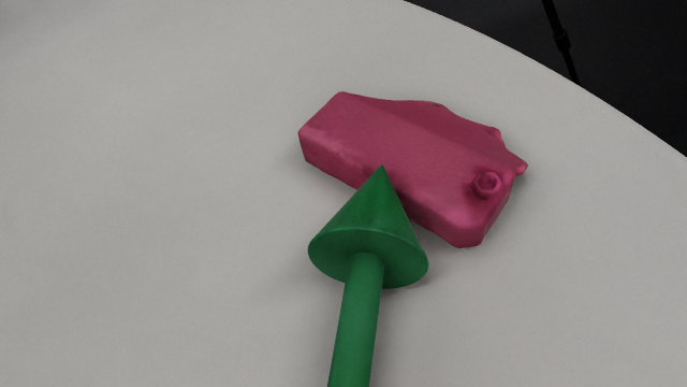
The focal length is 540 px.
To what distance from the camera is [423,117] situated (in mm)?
270

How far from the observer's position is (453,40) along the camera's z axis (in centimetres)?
32.7

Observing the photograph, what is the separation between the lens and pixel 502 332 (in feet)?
0.711

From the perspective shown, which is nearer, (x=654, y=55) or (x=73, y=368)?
(x=73, y=368)

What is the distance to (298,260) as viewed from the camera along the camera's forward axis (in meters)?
0.253

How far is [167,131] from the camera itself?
321 millimetres

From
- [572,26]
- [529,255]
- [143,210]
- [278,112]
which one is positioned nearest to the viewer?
[529,255]

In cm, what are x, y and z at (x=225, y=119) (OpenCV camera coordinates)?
(-6.9, -4.3, 31.8)

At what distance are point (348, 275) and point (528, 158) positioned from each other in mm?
116

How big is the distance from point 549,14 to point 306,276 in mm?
879

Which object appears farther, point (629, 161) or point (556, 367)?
point (629, 161)

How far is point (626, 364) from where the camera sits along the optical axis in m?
0.202

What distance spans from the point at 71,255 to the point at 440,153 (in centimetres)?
19.3

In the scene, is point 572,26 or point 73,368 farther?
point 572,26

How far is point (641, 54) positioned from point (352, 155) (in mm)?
1304

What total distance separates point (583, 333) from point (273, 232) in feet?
0.470

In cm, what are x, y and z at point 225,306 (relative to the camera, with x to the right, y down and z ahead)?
(-5.3, 5.1, 24.4)

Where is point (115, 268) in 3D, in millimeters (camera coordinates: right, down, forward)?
(-113, 37, 267)

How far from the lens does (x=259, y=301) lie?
0.243 meters

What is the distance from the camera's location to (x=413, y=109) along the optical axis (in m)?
0.277

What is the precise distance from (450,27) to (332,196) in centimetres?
14.1

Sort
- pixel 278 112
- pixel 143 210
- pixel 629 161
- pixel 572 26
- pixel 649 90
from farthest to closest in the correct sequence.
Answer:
pixel 572 26 → pixel 649 90 → pixel 278 112 → pixel 143 210 → pixel 629 161

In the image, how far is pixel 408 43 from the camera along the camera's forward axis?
1.090 ft
